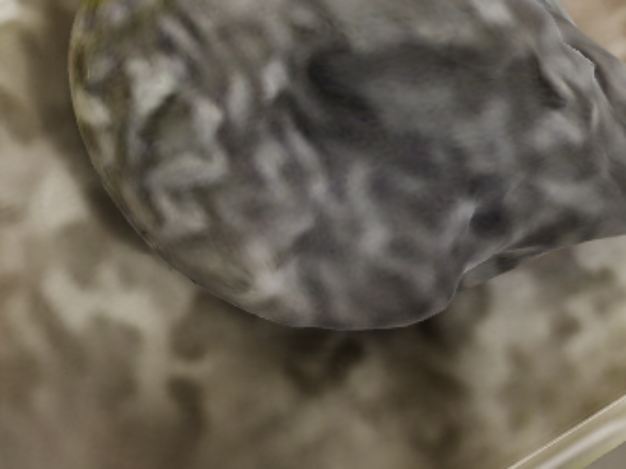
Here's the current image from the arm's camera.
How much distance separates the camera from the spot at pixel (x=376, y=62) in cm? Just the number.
13.5

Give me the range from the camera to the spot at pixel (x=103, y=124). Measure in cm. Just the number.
13.8

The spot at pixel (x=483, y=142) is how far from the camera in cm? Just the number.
12.5

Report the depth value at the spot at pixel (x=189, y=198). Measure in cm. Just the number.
14.1

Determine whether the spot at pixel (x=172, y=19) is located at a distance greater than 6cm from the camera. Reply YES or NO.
YES

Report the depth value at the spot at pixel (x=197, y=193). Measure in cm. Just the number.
14.0

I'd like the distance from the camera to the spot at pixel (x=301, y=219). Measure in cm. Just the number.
13.2

